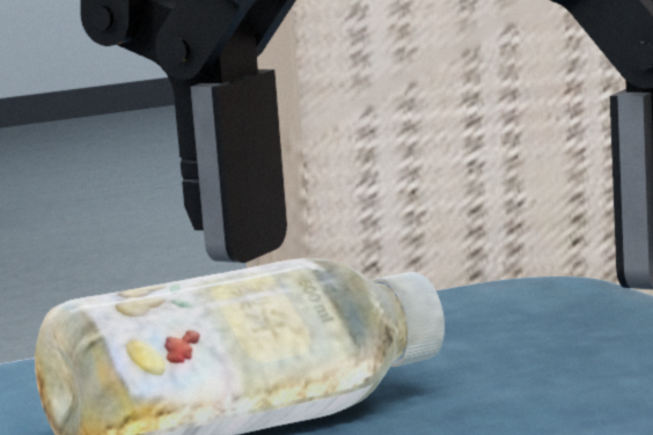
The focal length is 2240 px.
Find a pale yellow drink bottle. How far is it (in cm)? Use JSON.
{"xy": [97, 370], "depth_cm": 89.9}
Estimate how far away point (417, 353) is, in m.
0.987
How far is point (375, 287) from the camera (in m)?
0.972
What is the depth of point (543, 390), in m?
0.997
